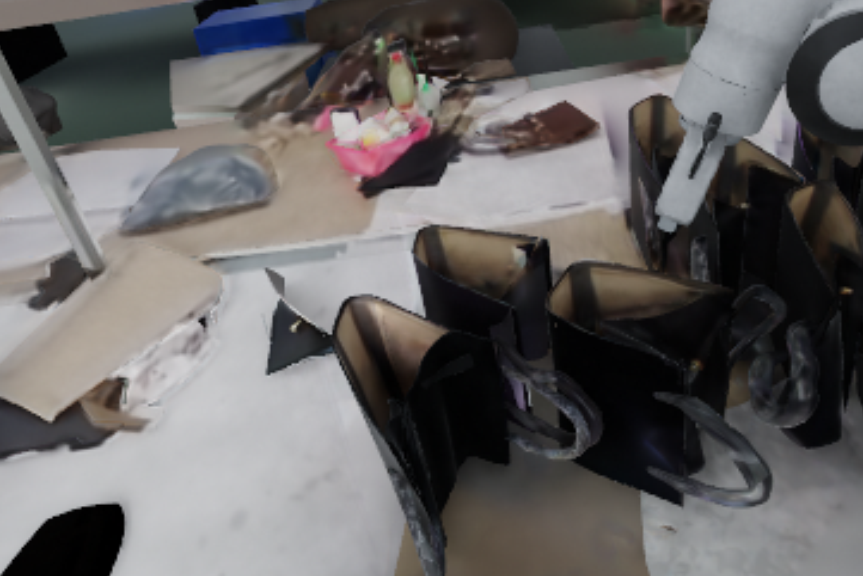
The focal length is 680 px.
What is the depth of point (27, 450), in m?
1.013
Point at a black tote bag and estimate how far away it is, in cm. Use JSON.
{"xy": [405, 364], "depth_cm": 86.2}
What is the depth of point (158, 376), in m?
1.100
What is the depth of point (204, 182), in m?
1.662
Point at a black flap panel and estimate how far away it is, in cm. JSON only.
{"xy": [44, 570], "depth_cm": 82.2}
